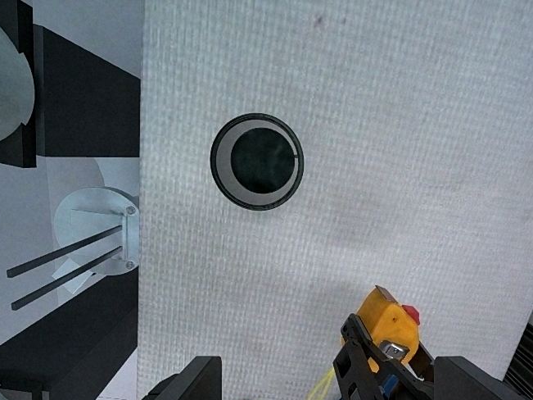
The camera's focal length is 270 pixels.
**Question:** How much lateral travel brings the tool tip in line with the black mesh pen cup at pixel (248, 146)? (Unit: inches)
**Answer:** Left: 2.9 in

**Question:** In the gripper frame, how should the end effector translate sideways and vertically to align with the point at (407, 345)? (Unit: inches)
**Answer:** Right: 3.6 in; down: 2.0 in

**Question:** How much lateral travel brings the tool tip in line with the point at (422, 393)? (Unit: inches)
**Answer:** Right: 2.9 in

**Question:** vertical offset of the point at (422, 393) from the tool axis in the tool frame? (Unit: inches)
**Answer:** Down: 2.2 in

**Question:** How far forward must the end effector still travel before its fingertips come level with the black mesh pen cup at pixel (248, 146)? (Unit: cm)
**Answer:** 24.8 cm

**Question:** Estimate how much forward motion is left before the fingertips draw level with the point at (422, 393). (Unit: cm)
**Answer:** 10.1 cm

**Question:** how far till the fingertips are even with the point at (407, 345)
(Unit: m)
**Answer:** 0.173 m

